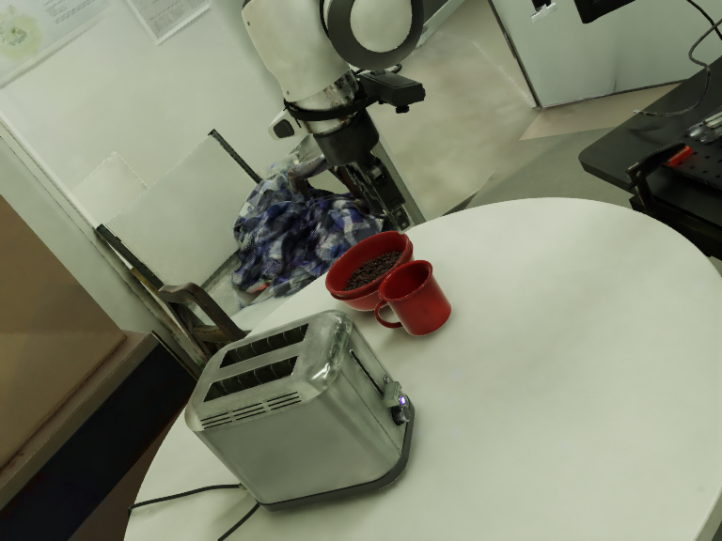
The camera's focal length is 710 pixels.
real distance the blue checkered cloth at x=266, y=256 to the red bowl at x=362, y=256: 751 millimetres.
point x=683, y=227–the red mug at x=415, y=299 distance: 398 millimetres.
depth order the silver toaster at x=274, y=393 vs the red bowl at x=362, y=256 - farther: The red bowl.
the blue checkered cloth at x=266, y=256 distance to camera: 1980 millimetres.
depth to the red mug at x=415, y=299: 1034 millimetres.
